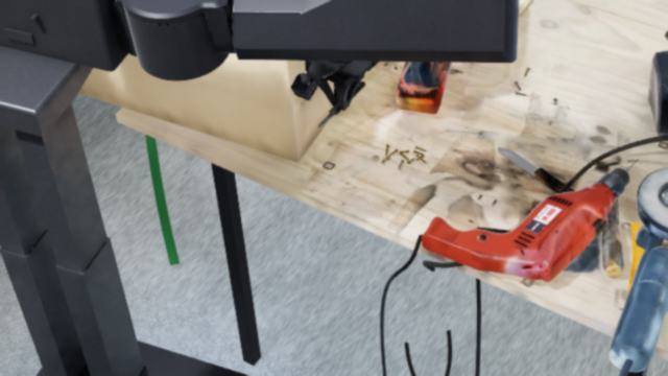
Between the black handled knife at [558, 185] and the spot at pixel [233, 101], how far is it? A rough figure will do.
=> 0.5 m
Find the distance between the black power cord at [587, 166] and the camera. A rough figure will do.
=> 1.8 m
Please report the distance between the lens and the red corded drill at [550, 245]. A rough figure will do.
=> 1.7 m
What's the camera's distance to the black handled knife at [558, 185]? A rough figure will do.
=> 1.8 m
